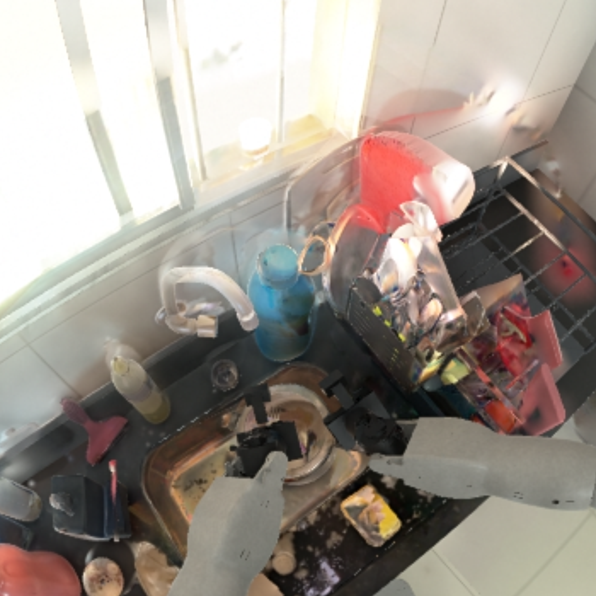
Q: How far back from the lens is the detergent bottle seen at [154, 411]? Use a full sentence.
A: The camera's distance to the detergent bottle seen at [154, 411] comes out to 92.3 cm.
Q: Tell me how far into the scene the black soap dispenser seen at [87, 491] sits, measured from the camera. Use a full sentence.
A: From where the picture was taken, the black soap dispenser seen at [87, 491] is about 78.3 cm away.
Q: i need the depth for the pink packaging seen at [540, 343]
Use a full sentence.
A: The distance from the camera to the pink packaging seen at [540, 343] is 79.5 cm.
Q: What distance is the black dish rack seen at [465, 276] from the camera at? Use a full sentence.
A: Along the camera's viewing axis, the black dish rack seen at [465, 276] is 113.0 cm out.
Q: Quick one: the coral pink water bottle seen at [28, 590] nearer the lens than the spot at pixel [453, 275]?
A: Yes
